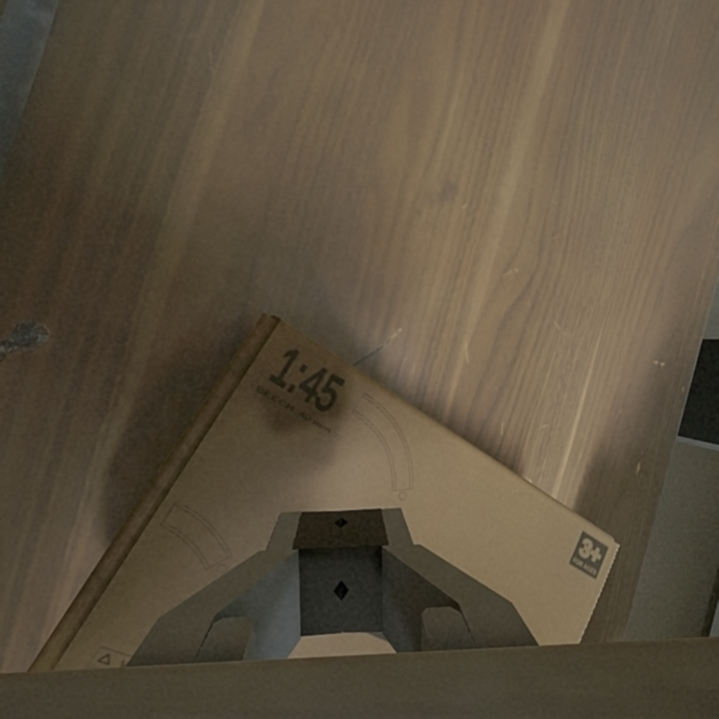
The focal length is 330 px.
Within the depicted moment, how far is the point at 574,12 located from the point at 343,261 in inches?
9.60

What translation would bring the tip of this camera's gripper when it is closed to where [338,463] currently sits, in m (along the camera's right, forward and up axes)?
(-0.004, 0.040, 0.005)

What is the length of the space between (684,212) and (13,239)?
43.9cm

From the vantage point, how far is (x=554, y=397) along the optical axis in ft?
0.79

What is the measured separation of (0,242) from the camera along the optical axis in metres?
0.15

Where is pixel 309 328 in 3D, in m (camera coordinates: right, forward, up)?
(-0.028, 0.189, 0.018)

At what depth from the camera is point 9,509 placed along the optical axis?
0.15 m

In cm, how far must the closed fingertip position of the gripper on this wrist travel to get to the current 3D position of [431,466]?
6.2

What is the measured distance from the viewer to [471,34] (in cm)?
20.9

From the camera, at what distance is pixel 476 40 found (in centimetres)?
21.0

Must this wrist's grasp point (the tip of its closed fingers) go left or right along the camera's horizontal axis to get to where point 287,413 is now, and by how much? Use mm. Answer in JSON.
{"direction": "left", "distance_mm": 21}

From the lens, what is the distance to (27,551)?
157 mm

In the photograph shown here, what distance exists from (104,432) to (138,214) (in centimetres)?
10.8

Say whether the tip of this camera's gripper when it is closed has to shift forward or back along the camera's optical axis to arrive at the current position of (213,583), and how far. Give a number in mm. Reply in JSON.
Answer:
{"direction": "back", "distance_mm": 30}

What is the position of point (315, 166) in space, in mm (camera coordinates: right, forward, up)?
(-24, 186, 108)

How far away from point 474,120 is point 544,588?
0.868 feet

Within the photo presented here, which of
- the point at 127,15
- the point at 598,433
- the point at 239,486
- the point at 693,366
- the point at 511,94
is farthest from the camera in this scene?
the point at 693,366

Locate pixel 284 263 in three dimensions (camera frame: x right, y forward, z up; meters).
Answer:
(-0.041, 0.184, 0.053)

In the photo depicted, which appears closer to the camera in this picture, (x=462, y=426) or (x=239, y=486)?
(x=239, y=486)

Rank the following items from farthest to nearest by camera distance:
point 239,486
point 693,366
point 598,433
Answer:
point 693,366 → point 598,433 → point 239,486

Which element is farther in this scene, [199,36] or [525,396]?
[525,396]

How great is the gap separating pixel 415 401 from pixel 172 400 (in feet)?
0.45

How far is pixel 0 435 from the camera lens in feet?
0.50

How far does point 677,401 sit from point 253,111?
37.2 cm

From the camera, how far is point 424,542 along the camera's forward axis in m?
0.14

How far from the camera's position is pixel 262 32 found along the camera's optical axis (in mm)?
175

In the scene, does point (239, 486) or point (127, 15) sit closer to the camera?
point (239, 486)
